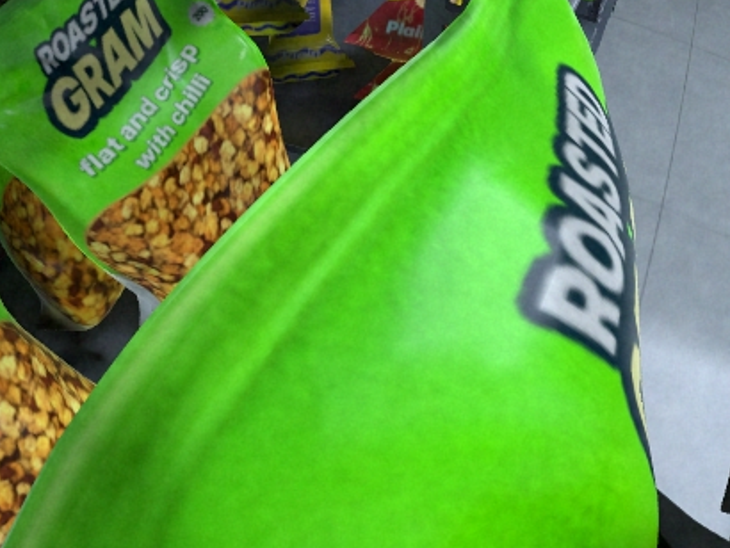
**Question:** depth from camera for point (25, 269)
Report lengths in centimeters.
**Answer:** It's roughly 29.4 cm from the lens.

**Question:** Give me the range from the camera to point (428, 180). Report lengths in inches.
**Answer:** Around 2.5 in.

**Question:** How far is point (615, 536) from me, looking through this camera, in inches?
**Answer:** 2.4 in.

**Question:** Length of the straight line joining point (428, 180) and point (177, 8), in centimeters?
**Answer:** My estimate is 28.7 cm.

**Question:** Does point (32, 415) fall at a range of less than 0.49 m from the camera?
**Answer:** Yes.

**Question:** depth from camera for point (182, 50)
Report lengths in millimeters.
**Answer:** Close to 289 mm.

